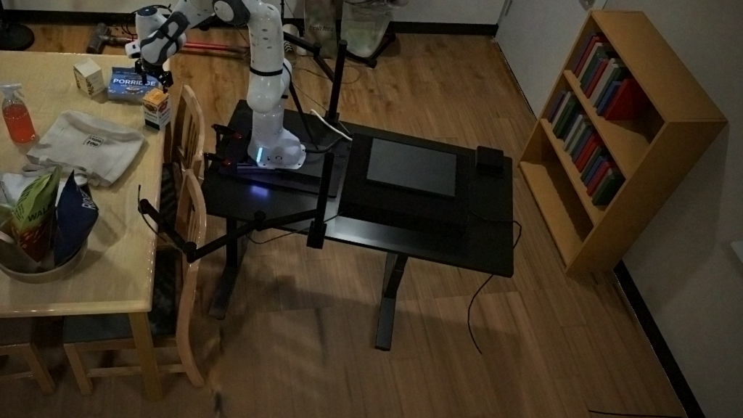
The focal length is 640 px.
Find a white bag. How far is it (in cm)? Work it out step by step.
Pixel: (96, 138)
Edge pixels: (39, 140), (128, 165)
Span in pixels = √((128 − 39)² + (165 − 140)²) = 92 px
True span ≈ 34.4 cm
Depth = focal length × true span ÷ span in pixels = 640 × 34.4 ÷ 92 = 239.3 cm
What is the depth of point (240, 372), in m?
2.77
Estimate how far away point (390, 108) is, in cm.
406.6
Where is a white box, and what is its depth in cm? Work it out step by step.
Pixel: (154, 123)
Edge pixels: (156, 87), (157, 132)
Span in pixels = √((157 − 156)² + (132 − 87)²) = 45 px
True span ≈ 17.5 cm
Depth = focal length × true span ÷ span in pixels = 640 × 17.5 ÷ 45 = 248.9 cm
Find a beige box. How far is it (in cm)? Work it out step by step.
Pixel: (85, 71)
Edge pixels: (84, 59), (93, 96)
Span in pixels = √((93 − 84)² + (96 − 59)²) = 38 px
True span ≈ 15.0 cm
Depth = focal length × true span ÷ span in pixels = 640 × 15.0 ÷ 38 = 252.6 cm
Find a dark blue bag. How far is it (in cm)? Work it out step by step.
Pixel: (72, 223)
Edge pixels: (56, 216), (92, 228)
Span in pixels = √((92 − 56)² + (228 − 216)²) = 38 px
True span ≈ 11.6 cm
Depth = focal length × true span ÷ span in pixels = 640 × 11.6 ÷ 38 = 195.4 cm
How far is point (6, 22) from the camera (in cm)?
379.7
